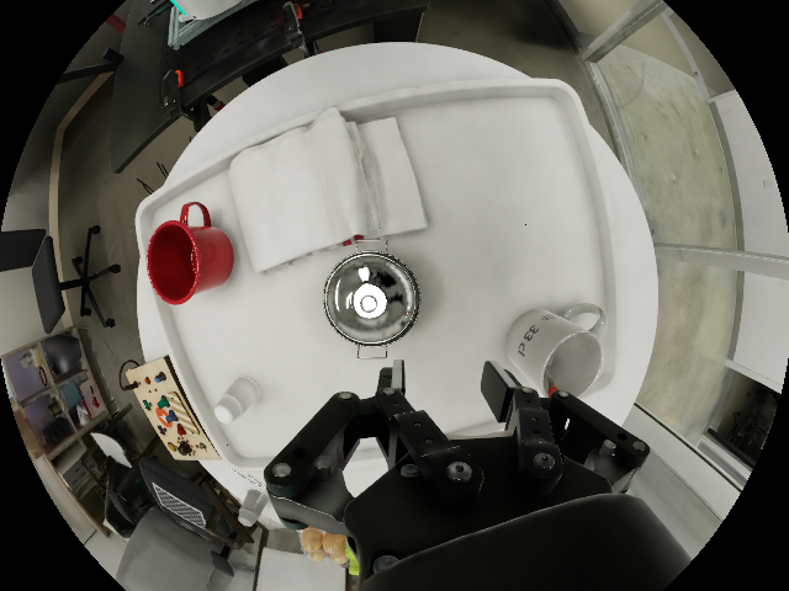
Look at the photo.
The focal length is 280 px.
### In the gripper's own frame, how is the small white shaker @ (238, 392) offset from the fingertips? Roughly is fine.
Left 23 centimeters, then down 10 centimeters, then forward 12 centimeters

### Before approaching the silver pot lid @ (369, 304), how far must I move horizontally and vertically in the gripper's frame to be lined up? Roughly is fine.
Left 5 centimeters, then up 2 centimeters

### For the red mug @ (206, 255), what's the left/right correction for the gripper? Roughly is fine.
Left 23 centimeters

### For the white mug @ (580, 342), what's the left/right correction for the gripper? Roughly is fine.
Right 18 centimeters

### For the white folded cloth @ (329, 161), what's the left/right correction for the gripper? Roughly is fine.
Left 10 centimeters

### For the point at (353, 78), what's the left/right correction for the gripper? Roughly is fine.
Left 8 centimeters

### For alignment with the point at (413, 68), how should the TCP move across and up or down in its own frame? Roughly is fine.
Left 1 centimeter / up 31 centimeters

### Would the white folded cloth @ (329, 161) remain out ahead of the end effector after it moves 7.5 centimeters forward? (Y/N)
Y

